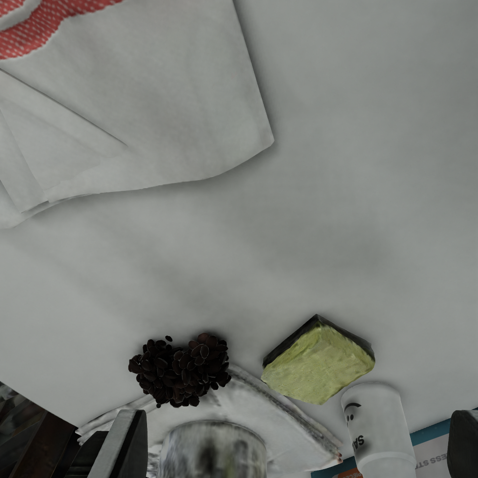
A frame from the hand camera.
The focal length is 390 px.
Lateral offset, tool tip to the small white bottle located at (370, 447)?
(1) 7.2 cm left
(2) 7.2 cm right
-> 2
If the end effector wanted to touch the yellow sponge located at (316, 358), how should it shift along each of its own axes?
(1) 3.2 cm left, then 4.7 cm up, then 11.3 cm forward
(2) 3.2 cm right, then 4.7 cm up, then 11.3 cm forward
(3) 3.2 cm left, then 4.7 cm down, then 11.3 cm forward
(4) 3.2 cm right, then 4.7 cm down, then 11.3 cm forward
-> 4
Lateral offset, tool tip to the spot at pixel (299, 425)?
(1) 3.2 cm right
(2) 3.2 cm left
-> 1
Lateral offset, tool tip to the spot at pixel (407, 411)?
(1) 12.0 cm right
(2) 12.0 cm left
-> 1
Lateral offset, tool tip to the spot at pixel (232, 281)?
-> 2.0 cm left
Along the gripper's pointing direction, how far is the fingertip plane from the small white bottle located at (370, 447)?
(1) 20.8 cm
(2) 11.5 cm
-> 2
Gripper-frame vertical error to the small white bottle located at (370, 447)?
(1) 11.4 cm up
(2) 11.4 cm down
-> 2
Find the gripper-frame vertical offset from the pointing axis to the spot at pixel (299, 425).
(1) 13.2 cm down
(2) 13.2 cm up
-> 1
